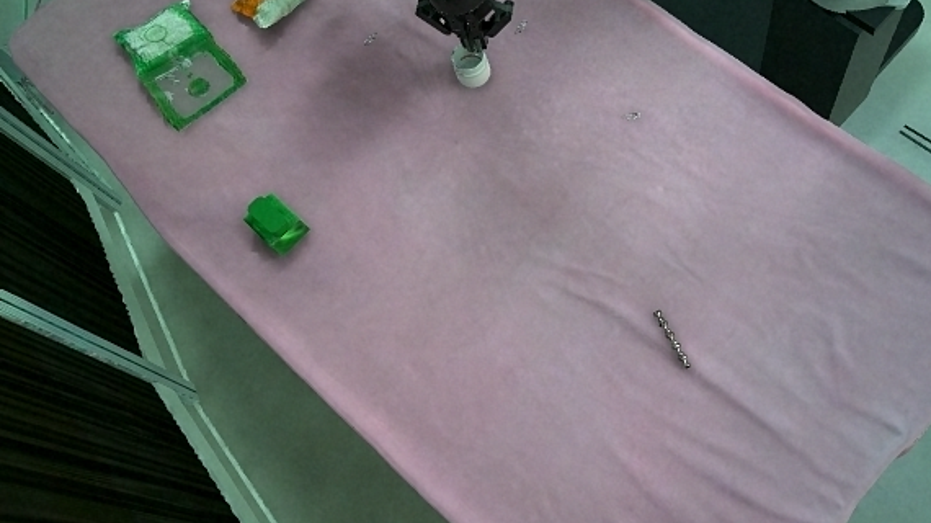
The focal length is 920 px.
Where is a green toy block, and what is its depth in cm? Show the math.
Location: (275, 226)
Edges: (253, 200), (296, 243)
Apparent span = sqrt((296 - 253)**2 + (243 - 200)**2) = 61 px
True span ~ 8.1 cm
Distance from the camera = focal length * true span / apparent span = 920 * 8.1 / 61 = 122.2 cm
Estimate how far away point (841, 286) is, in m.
1.140
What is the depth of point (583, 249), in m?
1.204
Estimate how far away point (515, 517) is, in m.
1.089
